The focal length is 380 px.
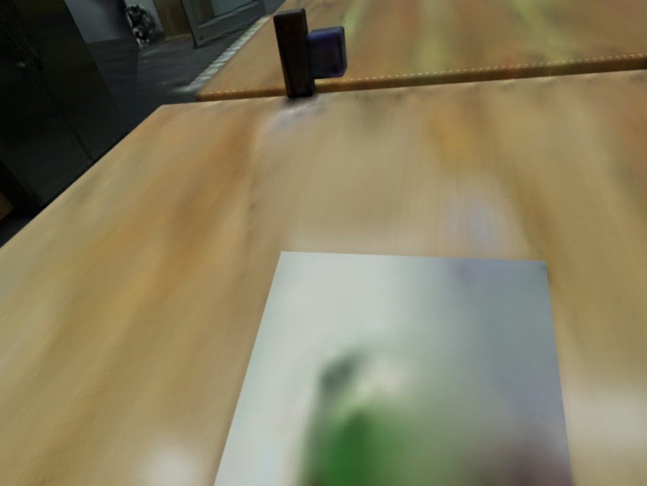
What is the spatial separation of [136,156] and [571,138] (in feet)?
1.41

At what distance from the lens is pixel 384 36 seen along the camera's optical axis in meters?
0.61

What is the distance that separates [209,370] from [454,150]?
0.27 m

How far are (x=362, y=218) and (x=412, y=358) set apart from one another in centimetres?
12.2

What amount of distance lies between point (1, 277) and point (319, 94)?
0.39m

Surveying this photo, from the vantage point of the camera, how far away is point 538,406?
18.6 centimetres

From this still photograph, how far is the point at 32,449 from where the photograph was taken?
0.19m

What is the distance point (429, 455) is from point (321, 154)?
27.5cm

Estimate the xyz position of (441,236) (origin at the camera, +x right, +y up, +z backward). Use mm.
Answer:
(79, 5, -276)

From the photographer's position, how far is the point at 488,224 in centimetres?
27.9

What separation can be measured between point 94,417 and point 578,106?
455 mm

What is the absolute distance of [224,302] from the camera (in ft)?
0.83

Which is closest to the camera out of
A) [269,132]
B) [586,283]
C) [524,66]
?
[586,283]

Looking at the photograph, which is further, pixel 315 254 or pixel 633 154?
pixel 633 154

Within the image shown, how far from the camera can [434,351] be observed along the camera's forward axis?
0.691ft

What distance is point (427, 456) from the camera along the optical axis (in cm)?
17.4

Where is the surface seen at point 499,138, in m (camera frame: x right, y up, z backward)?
(0.151, 0.092, -0.356)

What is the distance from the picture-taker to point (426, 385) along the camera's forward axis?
19.7 cm

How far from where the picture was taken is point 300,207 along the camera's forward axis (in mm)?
319

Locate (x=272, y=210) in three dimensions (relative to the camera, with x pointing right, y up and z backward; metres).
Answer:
(-0.044, 0.027, -0.321)

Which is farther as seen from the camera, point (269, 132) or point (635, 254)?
point (269, 132)

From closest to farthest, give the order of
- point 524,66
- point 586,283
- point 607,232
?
point 586,283 → point 607,232 → point 524,66

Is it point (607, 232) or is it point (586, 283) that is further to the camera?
point (607, 232)
